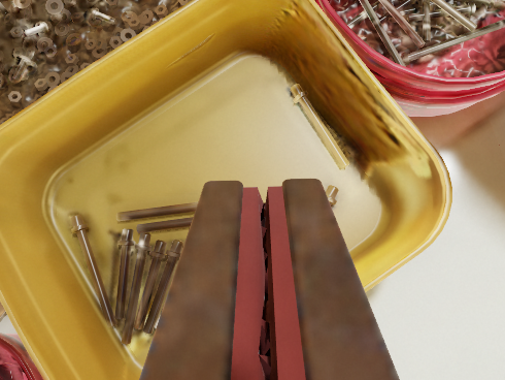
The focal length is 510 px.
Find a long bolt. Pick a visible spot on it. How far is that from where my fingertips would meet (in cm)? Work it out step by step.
Where the fingertips would meet: pixel (263, 238), depth: about 7.3 cm
Long bolt: pixel (168, 268), depth: about 28.6 cm
Forward = object depth - fingertip depth = 28.6 - 7.3 = 21.3 cm
Right of the fingertips: about -4.7 cm
Down from the fingertips: about 5.3 cm
Distance = sqrt(forward^2 + right^2 + down^2) = sqrt(21.3^2 + (-4.7)^2 + 5.3^2) = 22.4 cm
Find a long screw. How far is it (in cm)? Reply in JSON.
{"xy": [500, 23], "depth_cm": 27.2}
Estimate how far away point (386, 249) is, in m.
0.255
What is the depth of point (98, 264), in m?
0.296
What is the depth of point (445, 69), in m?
0.276
